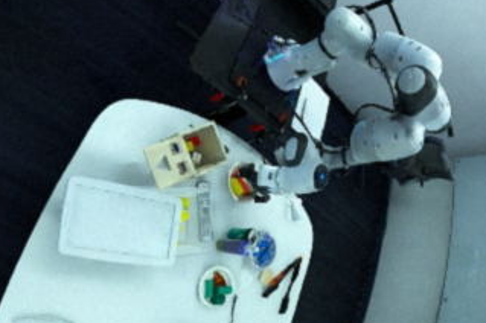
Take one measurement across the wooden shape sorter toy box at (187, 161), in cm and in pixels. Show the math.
Physical size ≈ 14.1 cm
Endpoints: (177, 132), (194, 178)
Size in the image = sqrt((194 - 177)^2 + (178 - 132)^2) = 49 px
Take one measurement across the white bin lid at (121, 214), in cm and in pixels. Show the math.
Physical size ≈ 20.1 cm
Endpoints: (113, 261), (126, 185)
Size in the image = sqrt((126 - 113)^2 + (261 - 185)^2) = 77 px
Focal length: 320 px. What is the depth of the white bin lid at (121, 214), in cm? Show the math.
Distance from the camera = focal length * physical size / size in the image = 320 * 20.1 / 77 = 83.5 cm
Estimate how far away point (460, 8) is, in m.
1.364
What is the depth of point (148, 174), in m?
0.995
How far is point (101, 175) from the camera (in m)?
0.911
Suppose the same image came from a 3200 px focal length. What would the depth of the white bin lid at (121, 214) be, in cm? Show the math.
Distance from the camera = focal length * physical size / size in the image = 3200 * 20.1 / 77 = 835.3 cm
